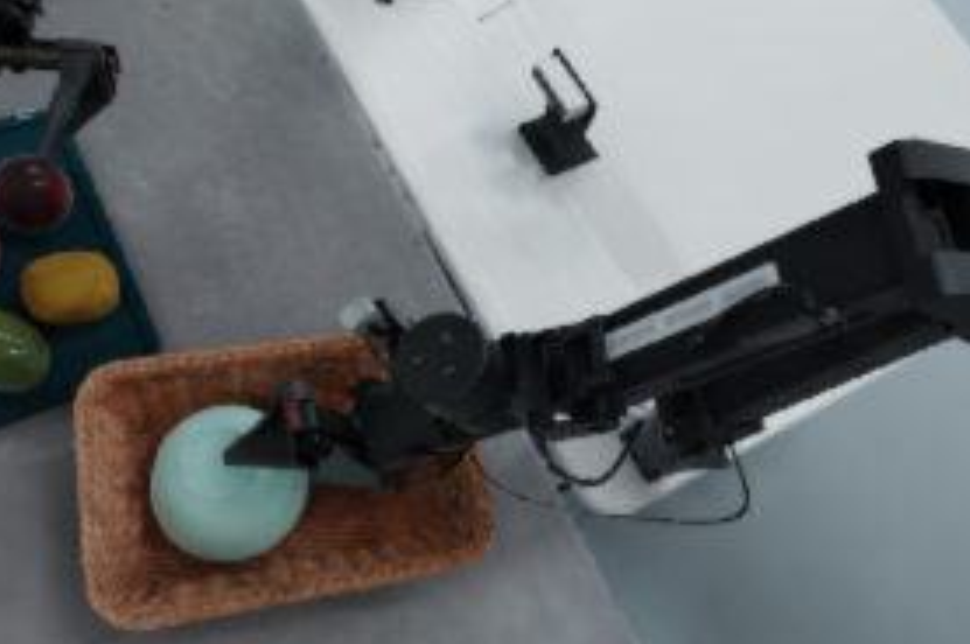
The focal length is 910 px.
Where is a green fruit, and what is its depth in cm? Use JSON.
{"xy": [5, 348], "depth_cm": 68.4}
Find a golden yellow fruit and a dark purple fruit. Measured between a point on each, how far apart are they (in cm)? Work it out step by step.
Golden yellow fruit: pixel (43, 288), depth ~ 71.1 cm
Dark purple fruit: pixel (36, 201), depth ~ 73.2 cm
Offset across the image ~ 7.3 cm
Depth offset = 73.2 - 71.1 = 2.1 cm
Straight-line distance = sqrt(offset across the image**2 + depth offset**2) = sqrt(7.3**2 + 2.1**2) = 7.6 cm
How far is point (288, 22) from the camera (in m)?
0.931
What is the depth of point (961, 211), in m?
0.486
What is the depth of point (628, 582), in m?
1.548
